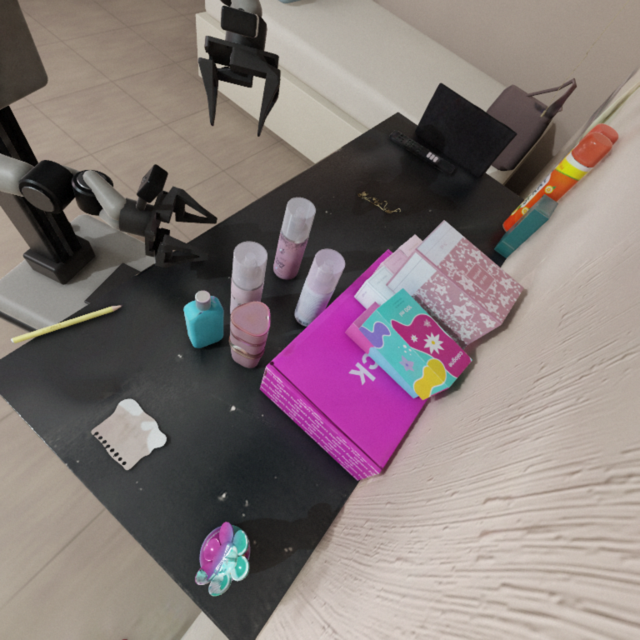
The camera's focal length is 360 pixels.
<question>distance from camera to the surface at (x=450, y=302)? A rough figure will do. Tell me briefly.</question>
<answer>Maybe 51 cm.</answer>
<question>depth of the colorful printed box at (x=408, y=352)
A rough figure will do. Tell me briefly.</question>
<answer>That's 48 cm.</answer>
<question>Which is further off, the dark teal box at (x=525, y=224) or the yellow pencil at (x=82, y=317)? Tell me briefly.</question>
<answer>The dark teal box lies farther out.</answer>
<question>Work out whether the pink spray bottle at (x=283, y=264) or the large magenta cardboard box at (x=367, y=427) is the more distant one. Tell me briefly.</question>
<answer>I'd go with the pink spray bottle.</answer>
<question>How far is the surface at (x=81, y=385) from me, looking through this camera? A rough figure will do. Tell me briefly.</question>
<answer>54 cm.</answer>
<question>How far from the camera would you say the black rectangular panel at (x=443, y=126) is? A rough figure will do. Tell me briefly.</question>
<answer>Maybe 104 cm.</answer>
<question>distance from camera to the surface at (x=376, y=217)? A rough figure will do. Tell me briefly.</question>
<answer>About 88 cm from the camera.</answer>
